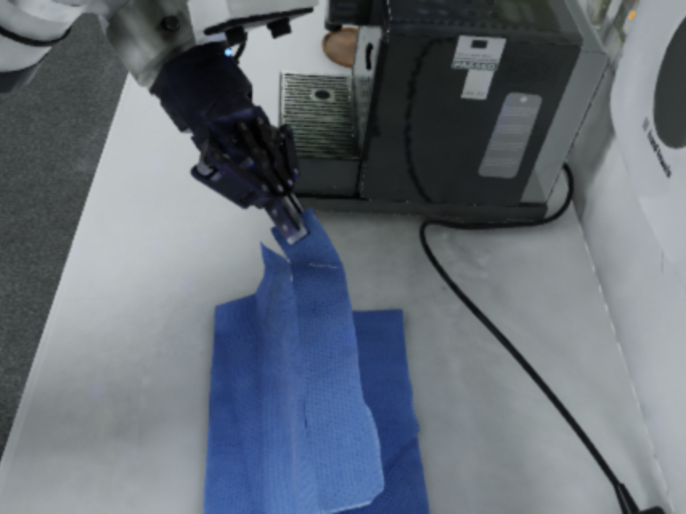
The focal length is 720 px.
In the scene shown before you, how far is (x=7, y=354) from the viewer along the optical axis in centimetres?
167.8

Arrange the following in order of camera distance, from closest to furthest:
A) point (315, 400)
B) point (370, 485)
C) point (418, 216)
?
1. point (370, 485)
2. point (315, 400)
3. point (418, 216)

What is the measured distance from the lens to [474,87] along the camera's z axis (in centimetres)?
71.3

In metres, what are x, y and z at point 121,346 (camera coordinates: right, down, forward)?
(-0.212, 0.085, 0.681)

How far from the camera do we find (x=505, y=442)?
2.165 ft

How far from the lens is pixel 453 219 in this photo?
2.792 ft

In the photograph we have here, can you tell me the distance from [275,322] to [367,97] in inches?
10.45

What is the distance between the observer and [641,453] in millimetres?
669

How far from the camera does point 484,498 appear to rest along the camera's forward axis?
62.1cm

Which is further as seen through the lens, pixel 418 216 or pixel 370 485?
pixel 418 216

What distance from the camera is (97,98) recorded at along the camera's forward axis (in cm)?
236.0

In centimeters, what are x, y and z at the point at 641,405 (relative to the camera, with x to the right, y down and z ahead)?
(28.6, 14.2, 69.8)

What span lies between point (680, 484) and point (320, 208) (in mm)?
449

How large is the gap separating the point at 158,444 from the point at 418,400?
240 millimetres

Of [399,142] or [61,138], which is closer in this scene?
[399,142]

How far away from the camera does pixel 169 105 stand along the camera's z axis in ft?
1.892

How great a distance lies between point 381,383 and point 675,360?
0.262m
